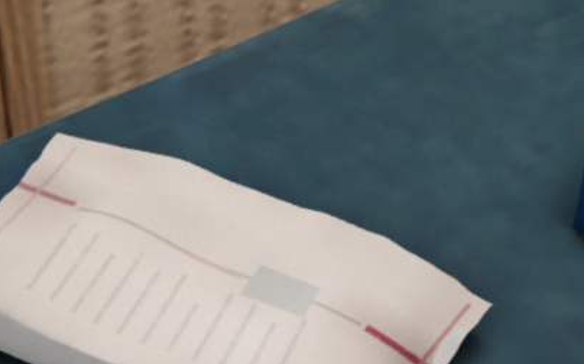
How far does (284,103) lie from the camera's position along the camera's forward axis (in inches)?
26.45

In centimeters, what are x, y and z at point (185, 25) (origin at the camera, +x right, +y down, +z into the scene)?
(-7.1, -10.5, 112.7)

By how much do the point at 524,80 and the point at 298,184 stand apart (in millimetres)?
114

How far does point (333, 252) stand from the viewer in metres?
0.581

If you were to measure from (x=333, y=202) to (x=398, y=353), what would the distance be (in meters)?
0.091

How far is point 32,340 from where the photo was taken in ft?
1.798

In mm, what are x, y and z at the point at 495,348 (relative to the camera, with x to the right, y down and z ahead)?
(70, 57, 578)

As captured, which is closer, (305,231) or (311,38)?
(305,231)

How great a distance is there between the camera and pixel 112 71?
3.667 ft

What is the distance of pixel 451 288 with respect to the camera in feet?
1.886

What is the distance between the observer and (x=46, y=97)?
3.592ft

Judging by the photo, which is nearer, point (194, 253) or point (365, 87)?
point (194, 253)

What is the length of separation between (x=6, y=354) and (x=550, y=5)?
11.54 inches

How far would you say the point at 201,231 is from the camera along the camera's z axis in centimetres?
58.3

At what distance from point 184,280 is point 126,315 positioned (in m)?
0.025

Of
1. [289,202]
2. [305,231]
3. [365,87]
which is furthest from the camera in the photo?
[365,87]

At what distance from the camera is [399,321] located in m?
0.565

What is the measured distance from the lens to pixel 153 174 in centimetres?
60.1

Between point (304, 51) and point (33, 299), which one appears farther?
point (304, 51)

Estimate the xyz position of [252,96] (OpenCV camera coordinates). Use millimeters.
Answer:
(-16, -35, 675)

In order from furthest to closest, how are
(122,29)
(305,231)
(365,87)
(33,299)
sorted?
(122,29), (365,87), (305,231), (33,299)

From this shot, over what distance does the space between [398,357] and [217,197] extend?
0.090 m

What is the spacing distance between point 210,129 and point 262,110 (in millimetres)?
24
